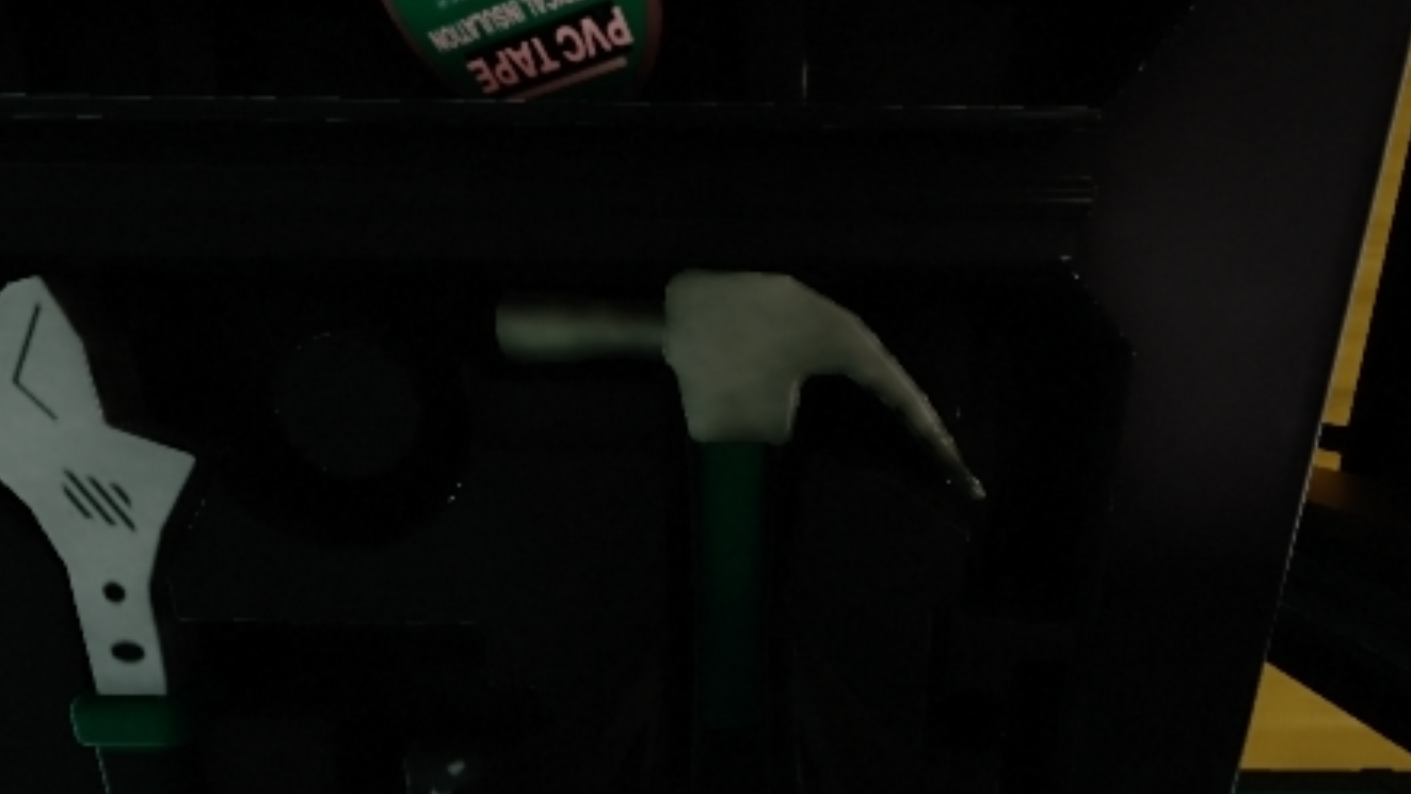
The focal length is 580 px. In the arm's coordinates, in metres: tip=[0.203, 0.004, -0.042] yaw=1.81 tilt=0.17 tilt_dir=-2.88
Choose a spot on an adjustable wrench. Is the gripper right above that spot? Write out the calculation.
Adjustable wrench: at (55, 414)
Spot straight below the gripper: (728, 639)
Error right in the image ≈ -0.144 m
Error up in the image ≈ 0.053 m
Image right, in the arm's axes = (cos(yaw), sin(yaw)) = (cos(1.81), sin(1.81)) = (-0.237, 0.972)
Image up, in the arm's axes = (-sin(yaw), cos(yaw)) = (-0.972, -0.237)
Move = error right × image right + error up × image up = -0.144 × (-0.237, 0.972) + 0.053 × (-0.972, -0.237) = (-0.017, -0.153) m
New position = tip + move = (0.203, 0.004) + (-0.017, -0.153) = (0.186, -0.149) m
Length of the move = √((-0.017)² + (-0.153)²) = 0.154 m
Lined up (within 0.02 m)? 0.154 ≥ 0.02, so no
